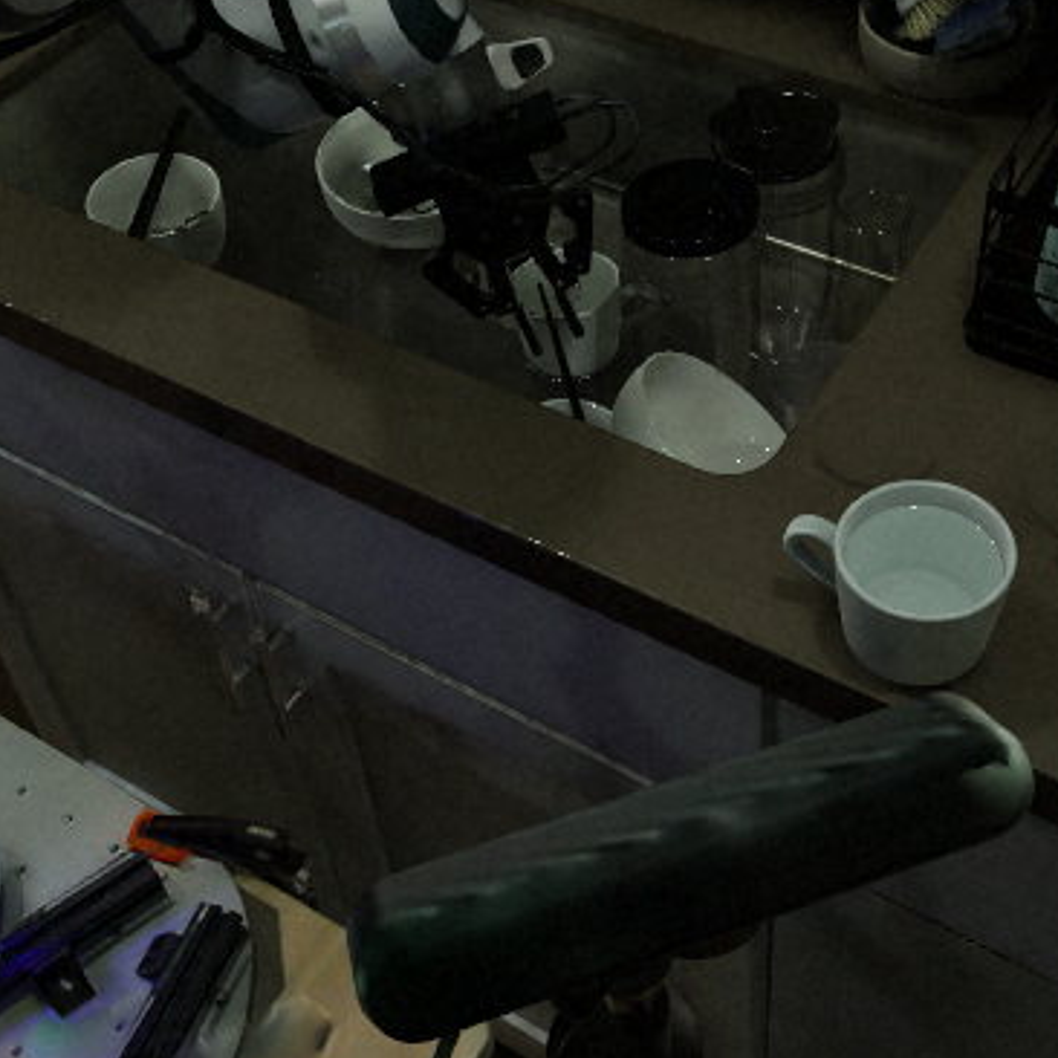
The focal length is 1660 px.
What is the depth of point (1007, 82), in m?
1.225
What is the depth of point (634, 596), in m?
0.920
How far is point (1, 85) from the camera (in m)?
1.322
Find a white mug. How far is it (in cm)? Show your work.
Position in the image: (897, 588)
Edge pixels: (867, 494), (977, 658)
Apparent size = sqrt((977 - 867)^2 + (658 - 494)^2) = 197 px
Physical size: about 9.9 cm
Distance from the camera = focal length * physical size / apparent size = 1660 * 9.9 / 197 = 83.4 cm
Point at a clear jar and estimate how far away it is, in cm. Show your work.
Position in the image: (724, 310)
Edge pixels: (639, 318), (760, 306)
Apparent size = sqrt((760 - 639)^2 + (318 - 306)^2) = 122 px
Physical size: about 8.6 cm
Distance from the camera = focal length * physical size / apparent size = 1660 * 8.6 / 122 = 117.0 cm
